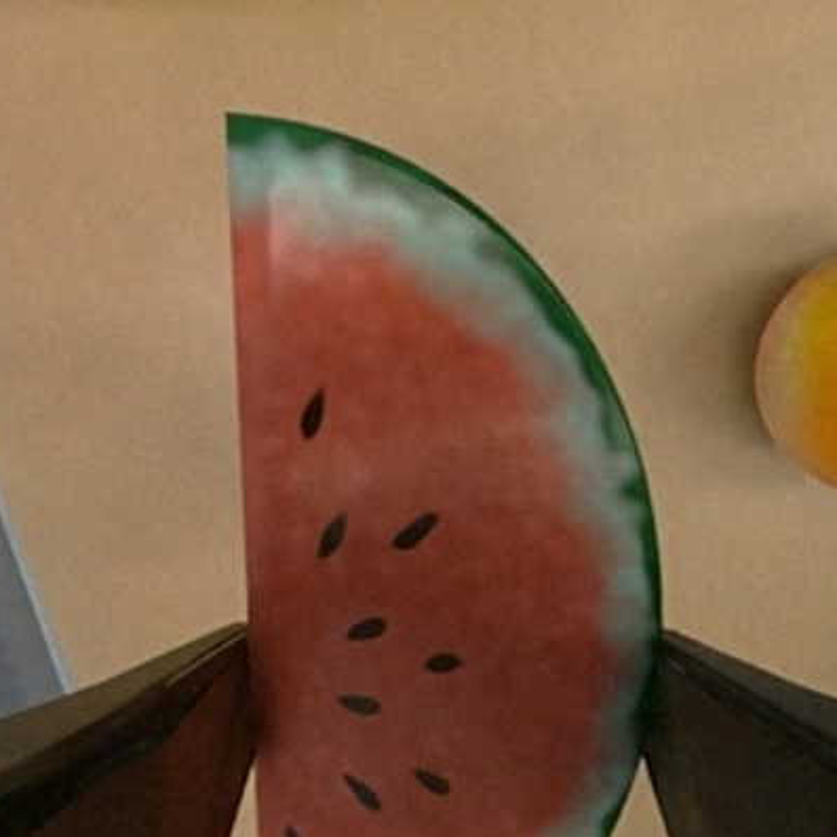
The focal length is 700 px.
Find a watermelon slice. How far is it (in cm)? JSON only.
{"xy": [431, 620], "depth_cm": 10.1}
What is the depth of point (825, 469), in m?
0.201
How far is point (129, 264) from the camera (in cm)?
24.1
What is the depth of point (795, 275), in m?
0.239
